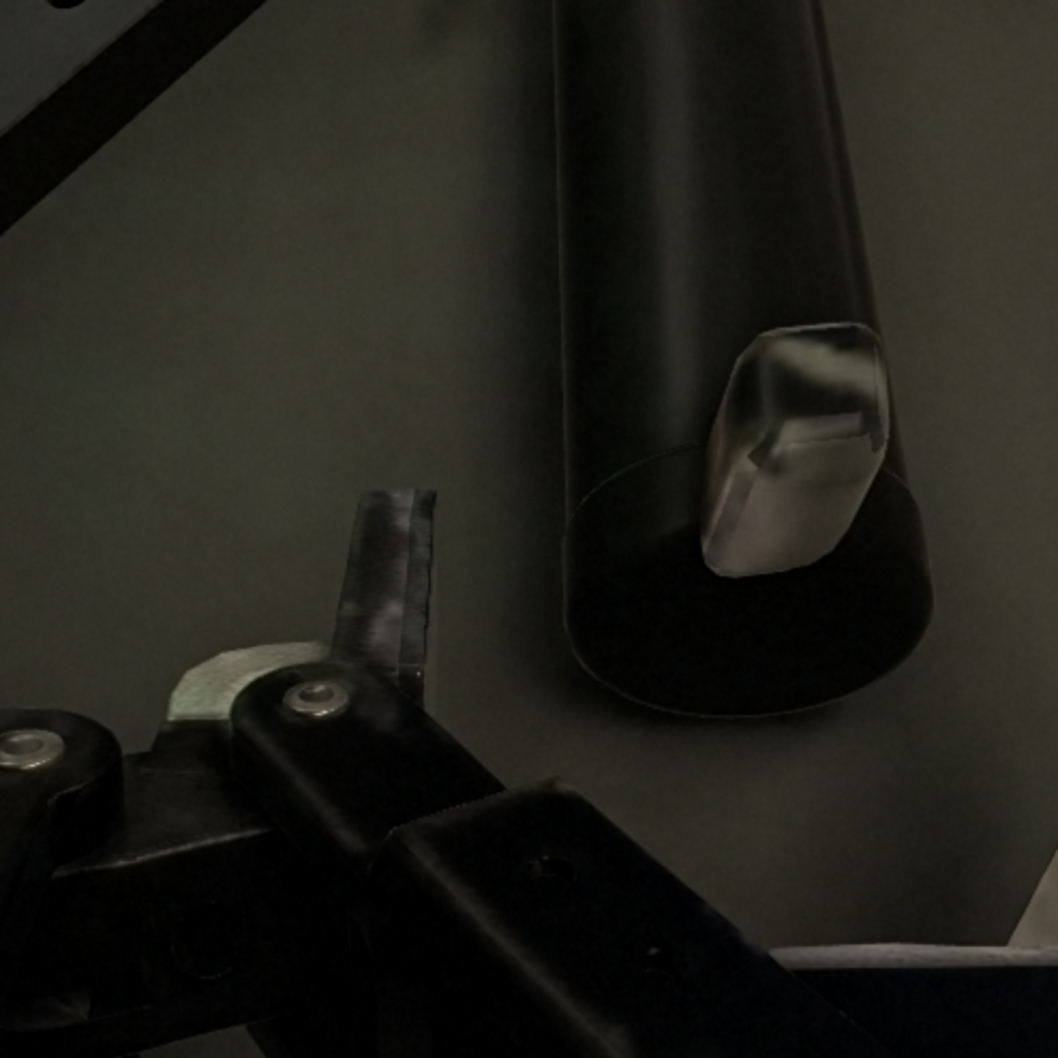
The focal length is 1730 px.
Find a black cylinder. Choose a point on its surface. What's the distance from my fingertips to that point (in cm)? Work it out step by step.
Where the fingertips would meet: at (784, 555), depth ≈ 17.2 cm
Black cylinder: at (679, 191), depth ≈ 20.4 cm
Forward = object depth - fingertip depth = 20.4 - 17.2 = 3.2 cm
Right of the fingertips ≈ -0.8 cm
Down from the fingertips ≈ -4.0 cm
Total distance = √(forward² + right² + down²) = √(3.2² + (-0.8)² + (-4.0)²) = 5.2 cm
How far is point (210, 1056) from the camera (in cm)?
18.3
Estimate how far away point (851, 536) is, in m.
0.176
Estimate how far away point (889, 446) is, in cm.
19.0
